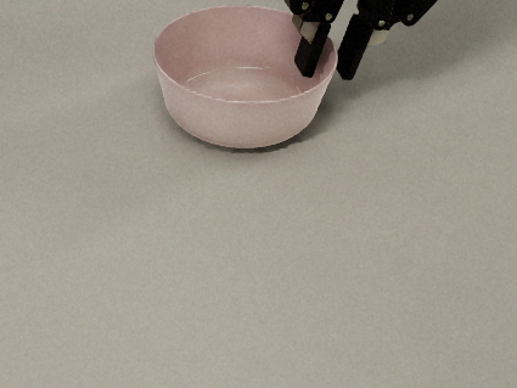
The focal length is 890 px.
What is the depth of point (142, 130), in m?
0.590
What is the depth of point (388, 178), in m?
0.556
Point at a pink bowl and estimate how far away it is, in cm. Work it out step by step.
Pixel: (253, 82)
Edge pixels: (158, 76), (331, 76)
Apparent size = 331 - 158 = 173 px
Actual size ≈ 11.3 cm
Distance = focal length * actual size / apparent size = 890 * 11.3 / 173 = 58.1 cm
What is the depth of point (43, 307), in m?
0.477
